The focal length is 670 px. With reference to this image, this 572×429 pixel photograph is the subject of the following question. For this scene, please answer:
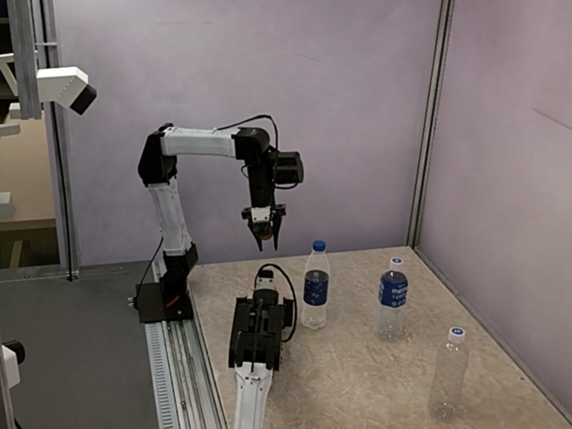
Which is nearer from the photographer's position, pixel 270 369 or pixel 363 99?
pixel 270 369

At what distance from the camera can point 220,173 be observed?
1.877m

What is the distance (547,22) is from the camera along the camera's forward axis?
4.753ft

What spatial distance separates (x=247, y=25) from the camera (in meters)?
1.720

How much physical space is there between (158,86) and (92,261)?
0.536 m

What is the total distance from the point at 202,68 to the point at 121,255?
0.579 meters

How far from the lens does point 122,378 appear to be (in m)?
1.463

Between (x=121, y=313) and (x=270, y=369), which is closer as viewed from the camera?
(x=270, y=369)

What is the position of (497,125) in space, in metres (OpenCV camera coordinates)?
(0.522, -0.220, 1.659)

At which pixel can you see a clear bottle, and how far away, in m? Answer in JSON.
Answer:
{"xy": [393, 302], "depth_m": 1.586}

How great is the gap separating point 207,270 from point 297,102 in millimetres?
534

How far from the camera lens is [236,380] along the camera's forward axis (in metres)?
1.145

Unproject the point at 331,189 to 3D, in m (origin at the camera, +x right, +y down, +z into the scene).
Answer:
(0.136, -0.074, 1.992)

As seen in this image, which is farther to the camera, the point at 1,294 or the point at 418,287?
the point at 418,287

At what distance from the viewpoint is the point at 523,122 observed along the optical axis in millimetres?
1557

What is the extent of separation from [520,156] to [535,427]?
0.608 m

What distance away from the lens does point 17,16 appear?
39.49 inches

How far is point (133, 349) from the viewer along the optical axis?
1.557 meters
